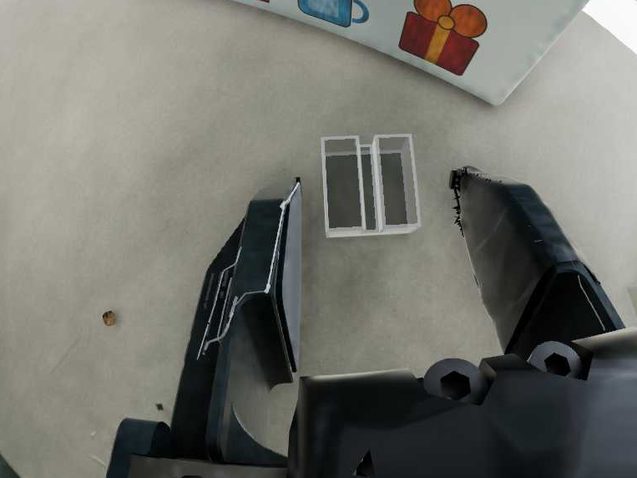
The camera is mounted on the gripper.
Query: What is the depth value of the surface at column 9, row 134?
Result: approx. 5.3 in
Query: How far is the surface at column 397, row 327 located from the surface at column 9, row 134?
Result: approx. 7.5 in
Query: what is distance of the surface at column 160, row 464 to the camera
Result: approx. 1.3 in
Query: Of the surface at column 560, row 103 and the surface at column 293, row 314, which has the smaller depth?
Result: the surface at column 293, row 314
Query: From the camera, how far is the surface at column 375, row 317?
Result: approx. 4.7 in
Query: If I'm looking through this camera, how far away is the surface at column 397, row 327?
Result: approx. 4.7 in
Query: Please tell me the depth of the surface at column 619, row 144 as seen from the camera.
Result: approx. 4.9 in
